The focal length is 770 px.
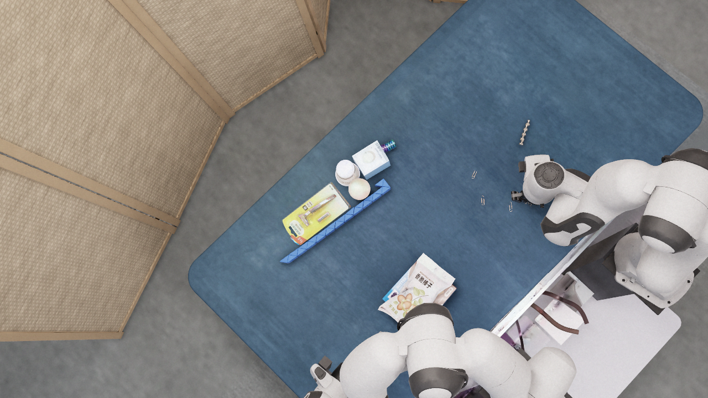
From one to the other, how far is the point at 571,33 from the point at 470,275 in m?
0.782

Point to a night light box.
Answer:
[365,162]

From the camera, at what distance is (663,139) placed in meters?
2.207

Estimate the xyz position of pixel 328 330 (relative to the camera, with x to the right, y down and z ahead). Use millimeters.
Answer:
(-72, 377, 2203)

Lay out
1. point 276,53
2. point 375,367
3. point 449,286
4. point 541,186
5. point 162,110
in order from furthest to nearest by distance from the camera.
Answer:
point 276,53, point 162,110, point 449,286, point 541,186, point 375,367

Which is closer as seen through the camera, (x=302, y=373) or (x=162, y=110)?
(x=302, y=373)

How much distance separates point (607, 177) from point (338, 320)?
92.0cm

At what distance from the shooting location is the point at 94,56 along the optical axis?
201.0 centimetres

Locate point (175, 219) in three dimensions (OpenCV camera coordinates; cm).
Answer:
(-70.0, 7.9, 300.1)

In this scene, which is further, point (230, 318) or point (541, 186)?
point (230, 318)

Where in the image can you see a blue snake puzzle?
(296, 254)

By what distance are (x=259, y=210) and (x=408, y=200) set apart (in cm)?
44.4

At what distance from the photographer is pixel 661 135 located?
2209 millimetres

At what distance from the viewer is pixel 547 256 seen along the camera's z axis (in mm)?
2181

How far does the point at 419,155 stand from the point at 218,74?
2.887ft

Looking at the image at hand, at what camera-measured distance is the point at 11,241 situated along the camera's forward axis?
2002 millimetres

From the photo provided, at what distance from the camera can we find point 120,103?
223.9 centimetres

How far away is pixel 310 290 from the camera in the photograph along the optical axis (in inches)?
87.68

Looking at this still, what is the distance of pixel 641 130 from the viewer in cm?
221.7

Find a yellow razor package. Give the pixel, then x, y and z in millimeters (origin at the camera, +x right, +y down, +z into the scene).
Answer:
(332, 209), at (-63, 30, 2258)
